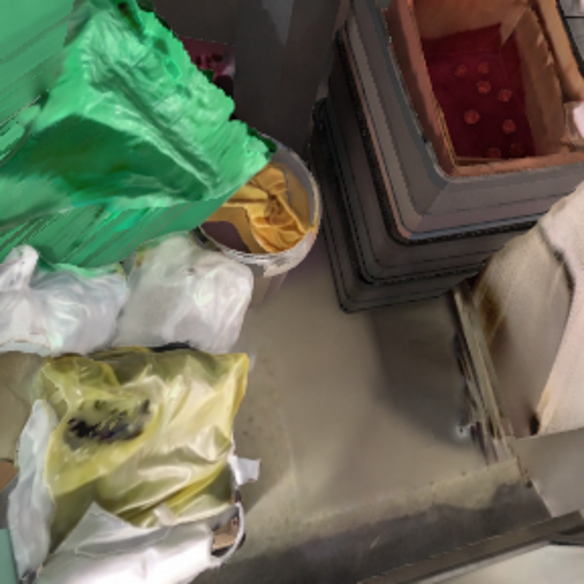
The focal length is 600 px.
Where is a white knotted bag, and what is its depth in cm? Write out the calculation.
Position in the image: (47, 313)
Endpoints: (17, 247), (32, 352)
Apparent size = sqrt((32 - 17)**2 + (352 - 247)**2) = 106 px
Physical size ~ 17.9 cm
Depth = focal length * physical size / apparent size = 600 * 17.9 / 106 = 101.3 cm
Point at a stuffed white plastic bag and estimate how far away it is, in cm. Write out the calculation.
Position in the image: (193, 276)
Endpoints: (125, 288), (251, 295)
Apparent size = sqrt((251 - 125)**2 + (295 - 288)**2) = 126 px
Physical size ~ 24.1 cm
Depth = focal length * physical size / apparent size = 600 * 24.1 / 126 = 114.8 cm
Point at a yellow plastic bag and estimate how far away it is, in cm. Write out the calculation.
Position in the image: (181, 449)
Endpoints: (144, 347), (146, 543)
Apparent size = sqrt((146 - 144)**2 + (543 - 347)**2) = 196 px
Physical size ~ 35.9 cm
Depth = focal length * physical size / apparent size = 600 * 35.9 / 196 = 109.9 cm
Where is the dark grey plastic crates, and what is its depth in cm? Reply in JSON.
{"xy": [441, 209], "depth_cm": 113.5}
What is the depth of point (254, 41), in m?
1.259
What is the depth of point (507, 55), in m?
1.341
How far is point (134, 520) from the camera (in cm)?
111.6
